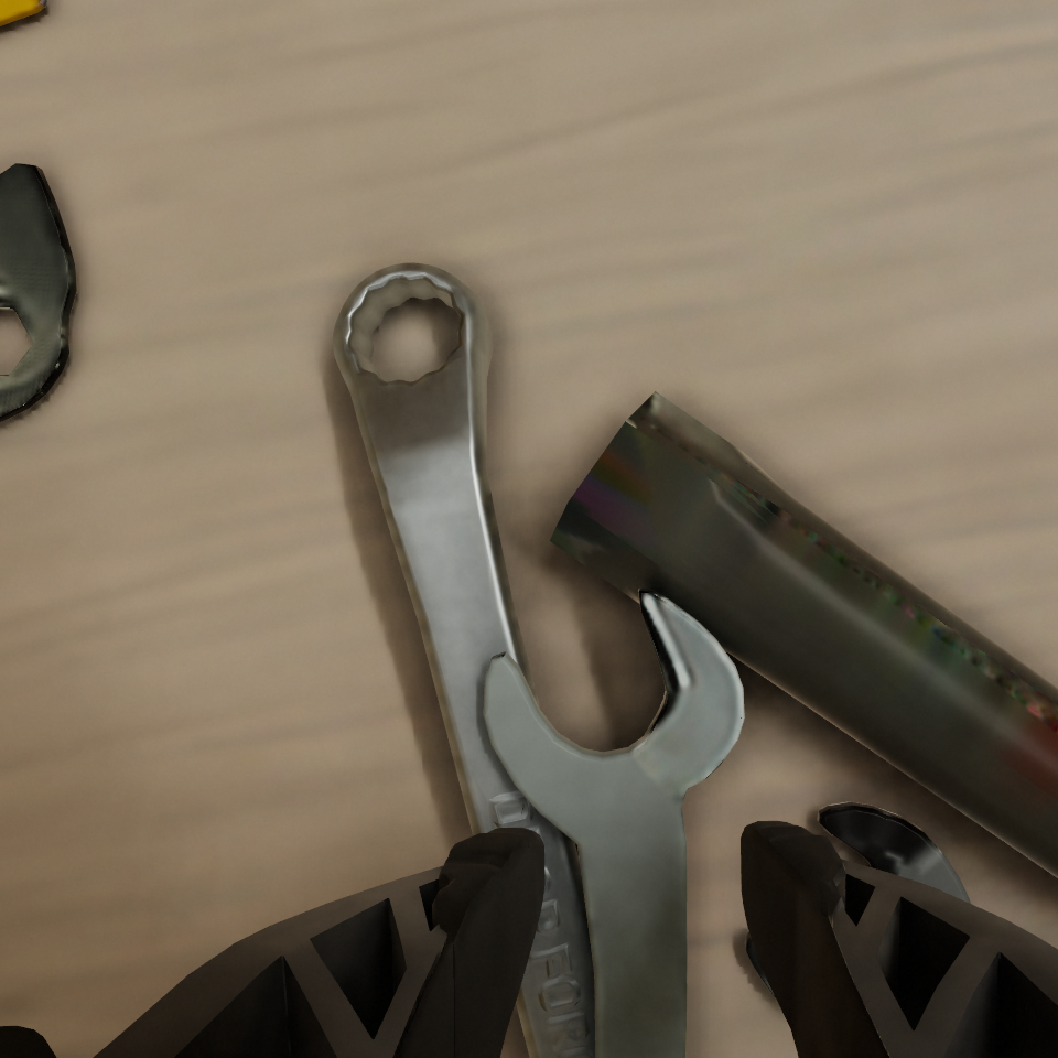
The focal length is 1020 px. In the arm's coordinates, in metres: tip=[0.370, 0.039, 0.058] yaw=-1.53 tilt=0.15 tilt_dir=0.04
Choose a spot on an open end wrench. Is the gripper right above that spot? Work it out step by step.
Open end wrench: pixel (695, 719)
Spot straight below the gripper: (647, 845)
Gap right in the image ≈ 0.006 m
Gap up in the image ≈ 0.017 m
Image right, in the arm's axes = (cos(yaw), sin(yaw)) = (cos(-1.53), sin(-1.53)) = (0.041, -0.999)
Image up, in the arm's axes = (-sin(yaw), cos(yaw)) = (0.999, 0.041)
Move = gap right × image right + gap up × image up = 0.006 × (0.041, -0.999) + 0.017 × (0.999, 0.041) = (0.017, -0.005) m
Target = tip + move = (0.370, 0.039) + (0.017, -0.005) = (0.387, 0.034) m
Length of the move = √(0.017² + (-0.005)²) = 0.018 m
Lined up (within 0.02 m)? 0.018 < 0.02, so yes
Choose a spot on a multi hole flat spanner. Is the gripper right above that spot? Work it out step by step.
Multi hole flat spanner: pixel (17, 240)
Spot straight below the gripper: (647, 845)
Gap right in the image ≈ -0.093 m
Gap up in the image ≈ 0.086 m
Image right, in the arm's axes = (cos(yaw), sin(yaw)) = (cos(-1.53), sin(-1.53)) = (0.041, -0.999)
Image up, in the arm's axes = (-sin(yaw), cos(yaw)) = (0.999, 0.041)
Move = gap right × image right + gap up × image up = -0.093 × (0.041, -0.999) + 0.086 × (0.999, 0.041) = (0.082, 0.096) m
Target = tip + move = (0.370, 0.039) + (0.082, 0.096) = (0.452, 0.135) m
Length of the move = √(0.082² + 0.096²) = 0.126 m
Lined up (within 0.02 m)? 0.126 ≥ 0.02, so no
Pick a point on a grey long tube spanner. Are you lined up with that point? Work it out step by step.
Grey long tube spanner: pixel (1026, 755)
Spot straight below the gripper: (647, 845)
Gap right in the image ≈ 0.049 m
Gap up in the image ≈ 0.012 m
Image right, in the arm's axes = (cos(yaw), sin(yaw)) = (cos(-1.53), sin(-1.53)) = (0.041, -0.999)
Image up, in the arm's axes = (-sin(yaw), cos(yaw)) = (0.999, 0.041)
Move = gap right × image right + gap up × image up = 0.049 × (0.041, -0.999) + 0.012 × (0.999, 0.041) = (0.014, -0.048) m
Target = tip + move = (0.370, 0.039) + (0.014, -0.048) = (0.384, -0.009) m
Length of the move = √(0.014² + (-0.048)²) = 0.050 m
Lined up (within 0.02 m)? 0.050 ≥ 0.02, so no
